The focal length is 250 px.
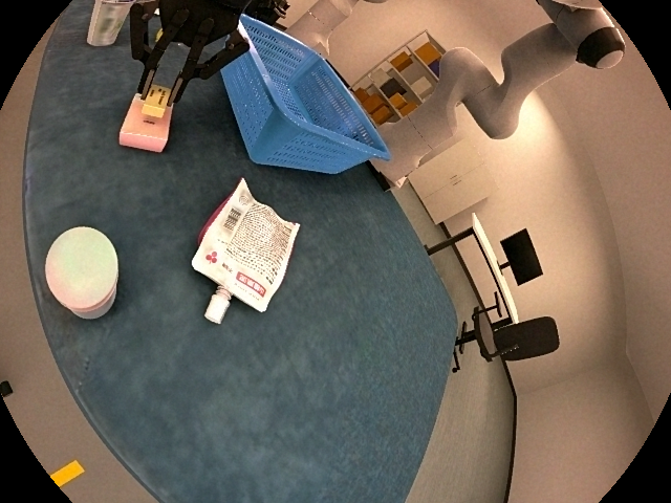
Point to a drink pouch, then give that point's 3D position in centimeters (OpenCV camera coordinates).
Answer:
(247, 237), at (-8.0, -1.3, 22.0)

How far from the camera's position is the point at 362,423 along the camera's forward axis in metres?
0.255

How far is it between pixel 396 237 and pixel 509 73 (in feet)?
1.492

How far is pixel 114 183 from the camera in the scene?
0.539ft

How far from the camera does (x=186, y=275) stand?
0.194 m

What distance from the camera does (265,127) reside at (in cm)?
26.2

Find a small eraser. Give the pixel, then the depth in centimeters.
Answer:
(157, 105), 17.5 centimeters

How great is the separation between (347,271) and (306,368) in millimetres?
160

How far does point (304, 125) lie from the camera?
23.7cm

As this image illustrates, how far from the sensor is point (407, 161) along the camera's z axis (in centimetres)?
57.8

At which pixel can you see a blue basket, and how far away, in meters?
(295, 130), 0.256 meters

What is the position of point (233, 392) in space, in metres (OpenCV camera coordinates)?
(-0.087, 0.120, 0.178)

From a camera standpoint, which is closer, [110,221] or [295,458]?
[110,221]

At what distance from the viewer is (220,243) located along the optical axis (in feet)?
0.686

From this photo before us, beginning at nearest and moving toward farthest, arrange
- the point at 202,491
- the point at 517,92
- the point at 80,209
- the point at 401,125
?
1. the point at 202,491
2. the point at 80,209
3. the point at 517,92
4. the point at 401,125

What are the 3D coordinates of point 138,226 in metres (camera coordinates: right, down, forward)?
(-0.174, -0.022, 0.174)

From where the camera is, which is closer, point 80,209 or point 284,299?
point 80,209

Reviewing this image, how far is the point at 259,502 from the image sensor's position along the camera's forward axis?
0.434 ft

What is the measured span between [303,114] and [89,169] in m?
0.430

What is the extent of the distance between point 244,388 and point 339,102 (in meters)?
0.504
